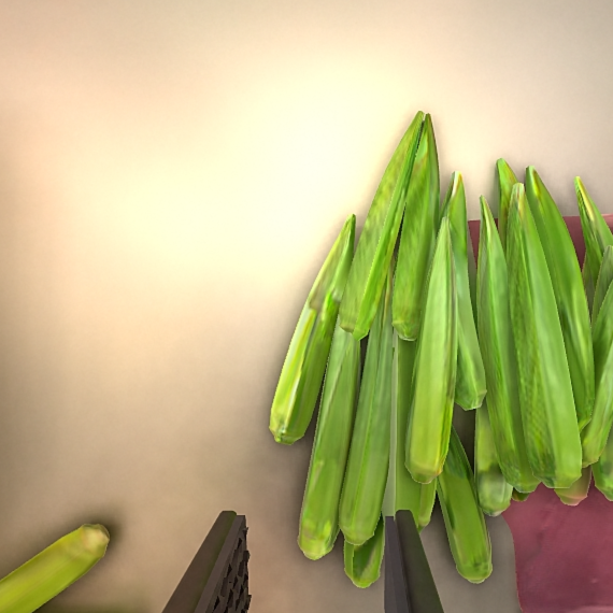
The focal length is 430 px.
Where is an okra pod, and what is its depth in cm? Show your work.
Location: (18, 587)
Endpoints: (20, 566), (45, 602)
Size in the image = √((45 − 20)² + (602 − 566)²) = 44 px
Physical size ≈ 2.3 cm
Distance = focal length × physical size / size in the image = 430 × 2.3 / 44 = 22.5 cm
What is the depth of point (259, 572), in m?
0.265
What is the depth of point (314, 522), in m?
0.243
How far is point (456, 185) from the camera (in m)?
0.267
